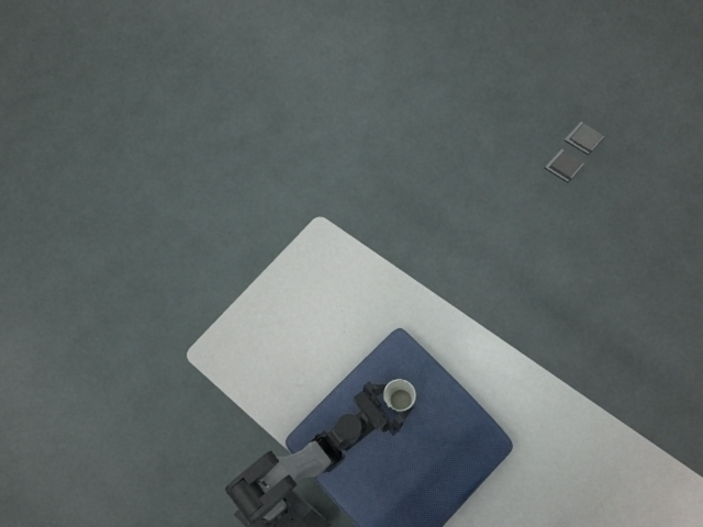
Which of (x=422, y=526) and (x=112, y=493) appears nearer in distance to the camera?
(x=422, y=526)

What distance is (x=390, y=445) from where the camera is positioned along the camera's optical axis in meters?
1.929

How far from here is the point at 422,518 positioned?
186.3cm

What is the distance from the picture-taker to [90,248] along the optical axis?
9.931ft

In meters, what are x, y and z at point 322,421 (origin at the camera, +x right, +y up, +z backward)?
(-0.074, -0.399, -1.960)

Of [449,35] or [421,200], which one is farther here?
[449,35]

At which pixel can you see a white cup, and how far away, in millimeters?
(400, 399), 1962 millimeters

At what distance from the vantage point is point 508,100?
10.452 feet

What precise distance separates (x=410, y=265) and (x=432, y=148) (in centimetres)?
51.3

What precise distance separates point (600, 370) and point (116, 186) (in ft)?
6.542

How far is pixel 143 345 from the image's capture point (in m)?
2.871

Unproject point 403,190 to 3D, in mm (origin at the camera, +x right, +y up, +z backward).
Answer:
(206, 288, -3056)

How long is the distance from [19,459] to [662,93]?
284.6 cm

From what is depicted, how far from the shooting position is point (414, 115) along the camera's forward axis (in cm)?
318.0

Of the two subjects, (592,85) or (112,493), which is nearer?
(112,493)

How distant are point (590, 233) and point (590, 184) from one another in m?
0.207

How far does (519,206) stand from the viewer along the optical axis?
3007 mm

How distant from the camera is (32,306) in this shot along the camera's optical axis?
9.673ft
